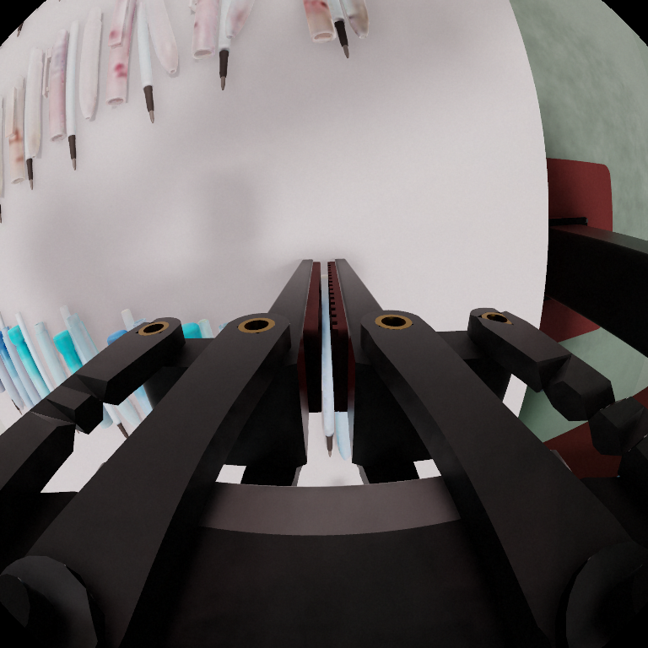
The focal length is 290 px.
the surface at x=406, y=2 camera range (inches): 2.9
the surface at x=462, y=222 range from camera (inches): 4.7
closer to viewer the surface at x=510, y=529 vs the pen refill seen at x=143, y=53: surface at x=510, y=529
